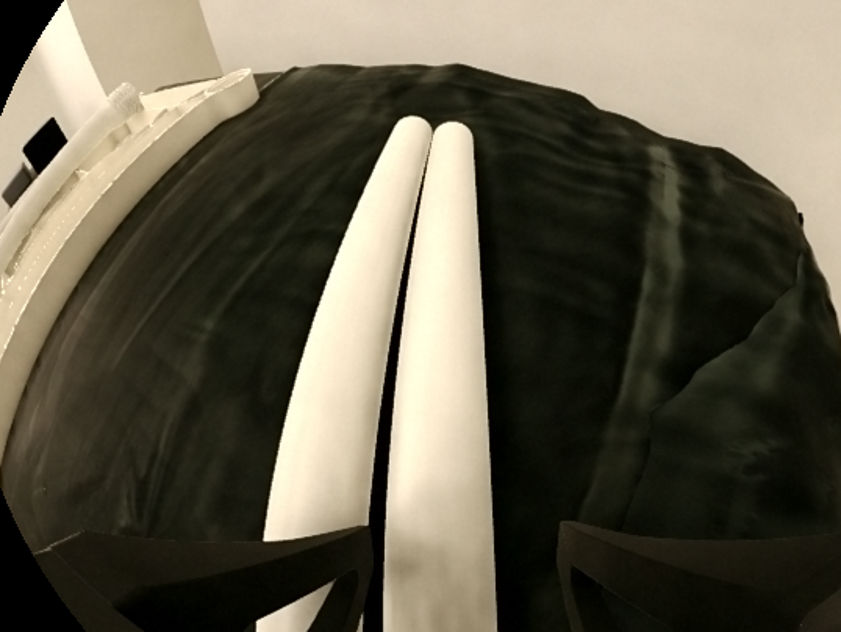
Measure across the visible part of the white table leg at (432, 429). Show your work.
Actual size ≈ 3.1 cm
Edges: (392, 430), (487, 428)
Size in pixels = sqrt((487 - 392)^2 + (430 - 428)^2) = 95 px
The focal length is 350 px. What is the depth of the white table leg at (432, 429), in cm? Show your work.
Distance = focal length * actual size / size in pixels = 350 * 3.1 / 95 = 11.4 cm
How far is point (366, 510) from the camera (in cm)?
9.9
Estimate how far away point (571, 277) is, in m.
0.172
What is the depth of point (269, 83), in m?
0.322
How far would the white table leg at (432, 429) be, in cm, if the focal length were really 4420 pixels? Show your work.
Distance = focal length * actual size / size in pixels = 4420 * 3.1 / 95 = 144.2 cm
